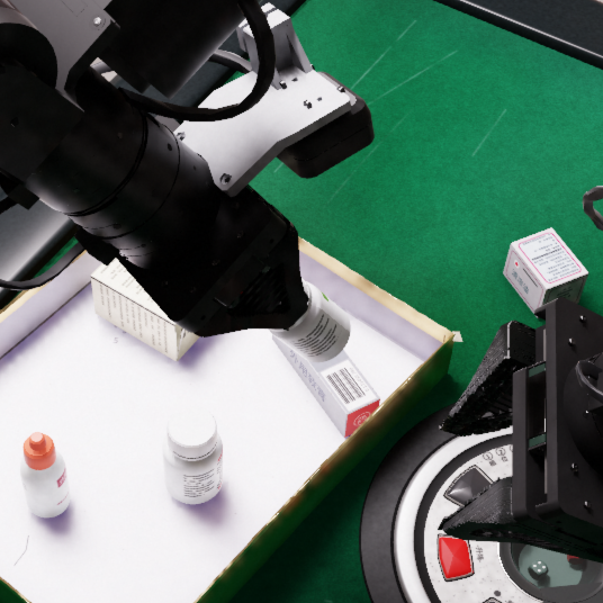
The distance from the camera to the white pill bottle located at [323, 340] is 69.9 cm.
The small medicine box located at [540, 268] lies at a distance from the white pill bottle located at [323, 340] of about 25.3 cm.
From where the picture was taken, the small white medicine bottle located at [197, 482] is about 78.7 cm away.
In the real scene, the small white medicine bottle located at [197, 482] and the spot at [461, 419] are separated by 19.3 cm, point to point.
Seen from the camera, the spot at [578, 518] lies at a depth of 55.7 cm.
Checking the spot at [223, 179] against the small medicine box located at [540, 268], the farther from the camera turns out to be the small medicine box located at [540, 268].
Of the spot at [131, 551] and the spot at [205, 115], the one sitting further away is the spot at [131, 551].
